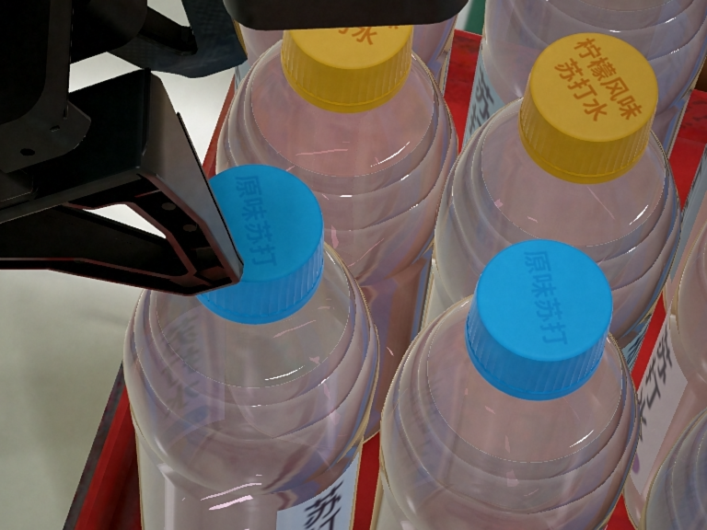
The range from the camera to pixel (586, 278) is 20.0 inches.
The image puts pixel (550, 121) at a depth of 21.0 inches.
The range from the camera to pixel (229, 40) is 19.2 inches.
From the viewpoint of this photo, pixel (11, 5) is 15.2 inches away.
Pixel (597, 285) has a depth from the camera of 20.0 inches.
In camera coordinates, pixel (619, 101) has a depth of 21.1 inches.
